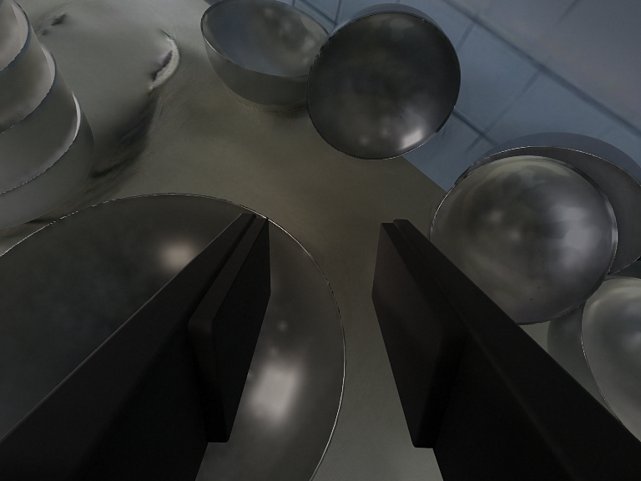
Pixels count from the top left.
1. Could you work out the distance between the surface at column 272, row 62 and the surface at column 318, row 269? Give it in cm. Number only.
27.5
2. Along the viewing direction, how far away is the surface at column 588, row 179? Give it in cm. Number only.
18.7
3. What depth would a depth sensor at the camera report for the surface at column 314, row 421? Give it in cm. Number only.
10.2
4. Let me know the depth of the surface at column 375, row 304. Give it in cm. Number only.
7.5
5. What distance separates the surface at column 375, row 304 from the surface at column 588, row 179? Give it in cm. Number only.
20.1
6. the depth at the surface at column 318, row 269? Give it in cm. Number only.
11.8
